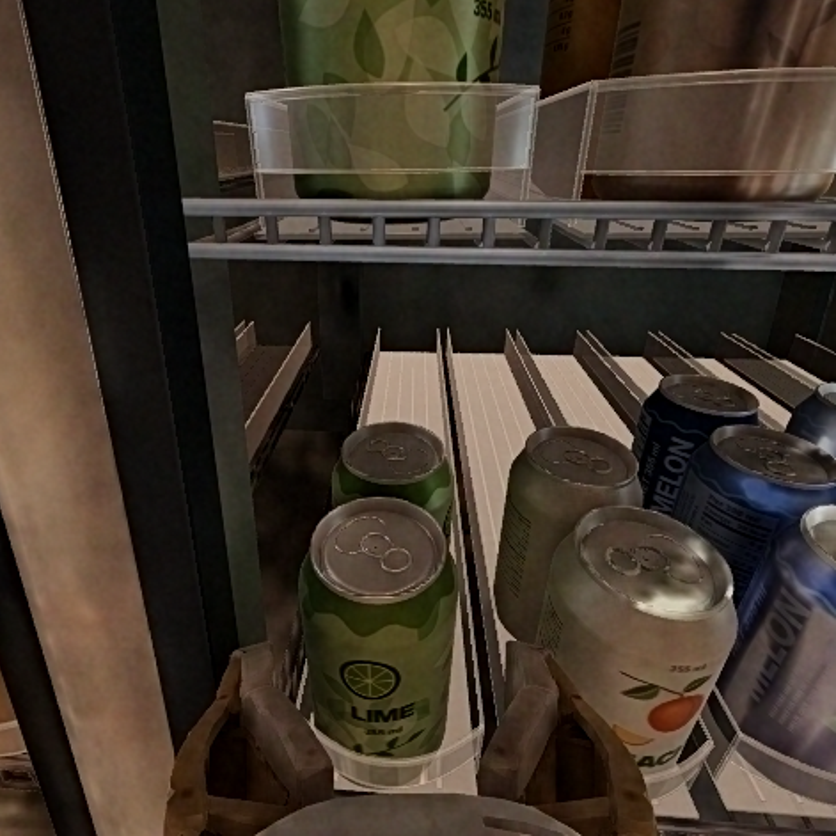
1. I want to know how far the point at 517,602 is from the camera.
It's 261 millimetres away.
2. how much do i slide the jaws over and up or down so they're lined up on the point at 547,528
78 millimetres to the right and 40 millimetres up should do it.
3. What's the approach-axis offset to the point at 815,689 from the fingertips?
It's 7 millimetres.
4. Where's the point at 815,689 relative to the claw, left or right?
My answer: right.
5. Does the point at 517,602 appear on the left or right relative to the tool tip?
Easy: right.
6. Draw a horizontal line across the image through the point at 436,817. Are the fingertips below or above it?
In the image, the fingertips are above the point at 436,817.
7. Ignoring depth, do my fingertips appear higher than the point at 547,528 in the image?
No.
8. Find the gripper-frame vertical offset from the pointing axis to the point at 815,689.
Moving 13 millimetres down aligns it.
